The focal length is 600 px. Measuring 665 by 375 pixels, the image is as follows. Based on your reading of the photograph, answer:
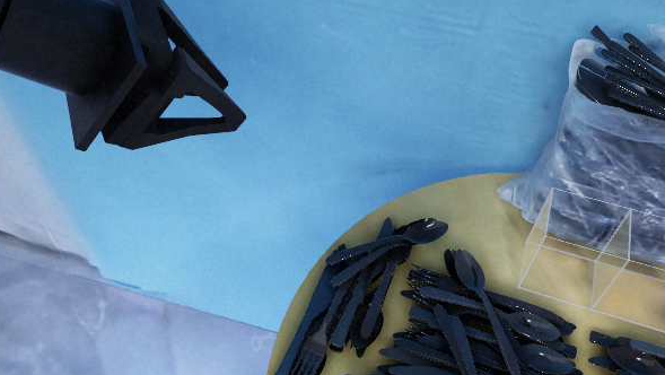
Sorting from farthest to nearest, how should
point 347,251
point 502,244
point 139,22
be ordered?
point 502,244
point 347,251
point 139,22

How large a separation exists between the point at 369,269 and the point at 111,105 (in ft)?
1.232

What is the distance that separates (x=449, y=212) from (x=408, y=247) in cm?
8.3

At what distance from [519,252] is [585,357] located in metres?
0.128

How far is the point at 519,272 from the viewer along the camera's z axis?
65.1cm

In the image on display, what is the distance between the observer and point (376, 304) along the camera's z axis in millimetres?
598

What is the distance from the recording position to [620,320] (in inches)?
24.36

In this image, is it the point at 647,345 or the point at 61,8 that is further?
the point at 647,345

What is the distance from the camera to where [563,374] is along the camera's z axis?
0.574m

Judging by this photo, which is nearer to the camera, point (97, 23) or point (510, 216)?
point (97, 23)

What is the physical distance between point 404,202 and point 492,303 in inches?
6.20

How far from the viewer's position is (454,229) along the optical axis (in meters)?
0.685

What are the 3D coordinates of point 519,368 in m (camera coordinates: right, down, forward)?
(0.176, 0.170, 0.568)

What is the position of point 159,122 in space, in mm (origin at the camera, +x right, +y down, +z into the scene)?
(-106, -40, 370)

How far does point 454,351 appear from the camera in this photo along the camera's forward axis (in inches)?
22.15

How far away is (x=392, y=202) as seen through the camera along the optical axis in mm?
707

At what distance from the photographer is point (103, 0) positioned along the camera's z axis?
331 mm
